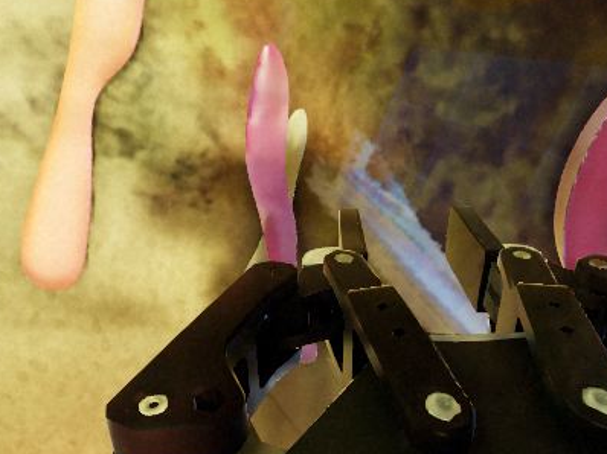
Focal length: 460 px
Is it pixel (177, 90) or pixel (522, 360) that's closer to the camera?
Pixel (522, 360)
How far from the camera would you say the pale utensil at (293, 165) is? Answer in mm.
216 mm
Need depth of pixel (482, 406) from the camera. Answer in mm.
79 mm
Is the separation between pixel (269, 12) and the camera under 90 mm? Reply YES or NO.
NO
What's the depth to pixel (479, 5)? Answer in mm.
210 mm
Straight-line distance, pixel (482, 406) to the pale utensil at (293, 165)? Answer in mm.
154 mm
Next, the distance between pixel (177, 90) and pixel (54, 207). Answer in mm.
70 mm
